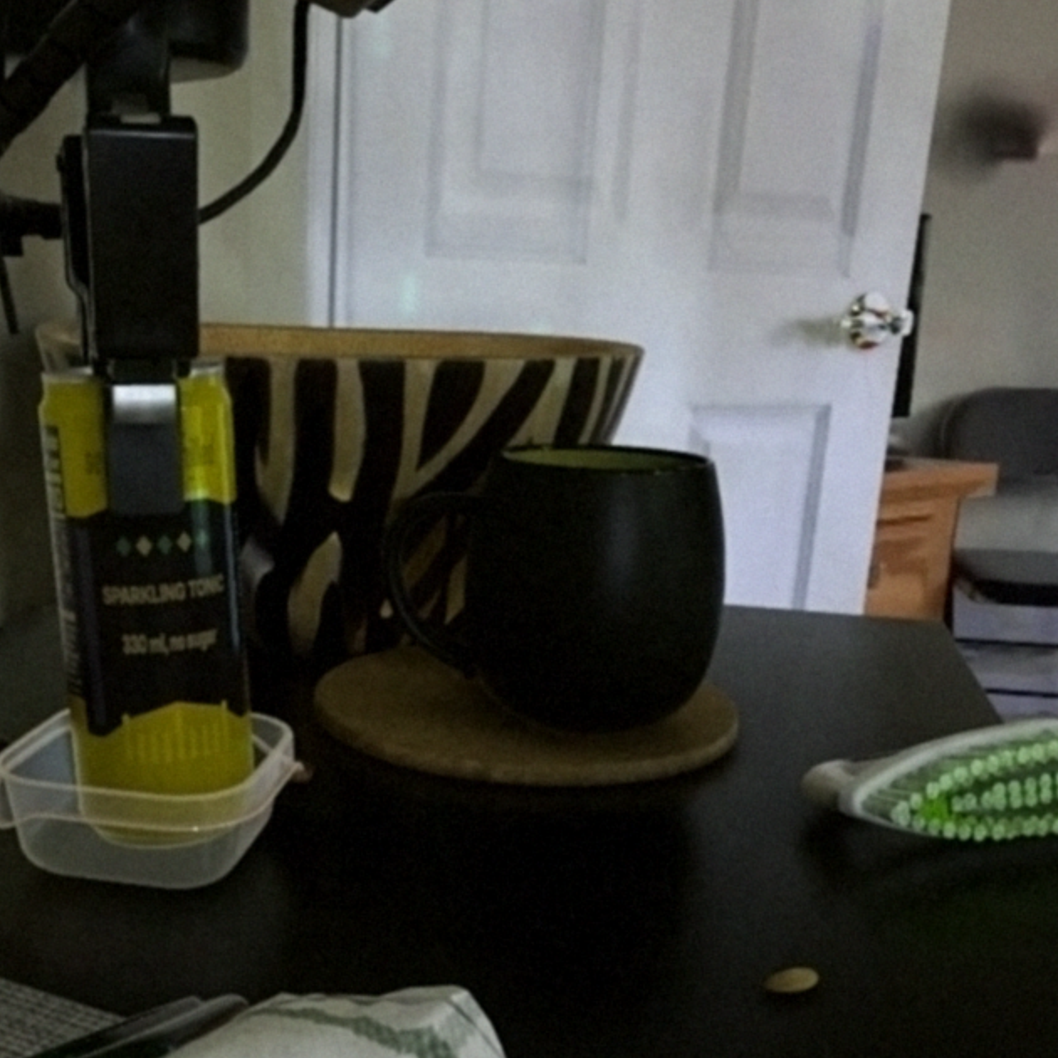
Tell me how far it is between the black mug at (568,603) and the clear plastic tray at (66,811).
20.3 cm

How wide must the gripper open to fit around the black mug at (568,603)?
13.5 cm

